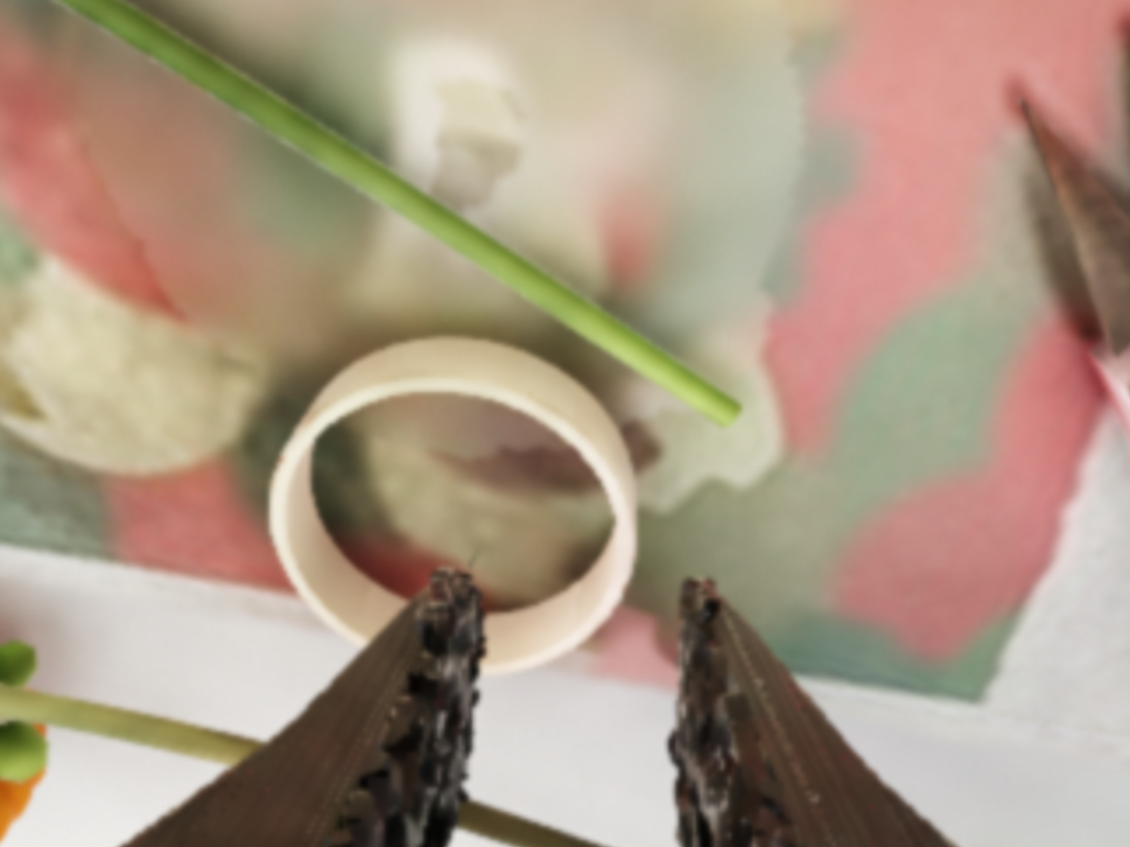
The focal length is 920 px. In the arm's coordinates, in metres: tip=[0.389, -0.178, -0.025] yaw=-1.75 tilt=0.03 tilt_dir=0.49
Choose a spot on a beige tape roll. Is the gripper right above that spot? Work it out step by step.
Beige tape roll: at (585, 428)
Going straight down, the gripper lands at: (589, 462)
Gap right in the image ≈ -0.001 m
Gap up in the image ≈ 0.011 m
Image right, in the arm's axes = (cos(yaw), sin(yaw)) = (cos(-1.75), sin(-1.75)) = (-0.178, -0.984)
Image up, in the arm's axes = (-sin(yaw), cos(yaw)) = (0.984, -0.178)
Move = gap right × image right + gap up × image up = -0.001 × (-0.178, -0.984) + 0.011 × (0.984, -0.178) = (0.011, -0.001) m
Target = tip + move = (0.389, -0.178) + (0.011, -0.001) = (0.400, -0.179) m
Length of the move = √(0.011² + (-0.001)²) = 0.011 m
Lined up (within 0.02 m)? 0.011 < 0.02, so yes
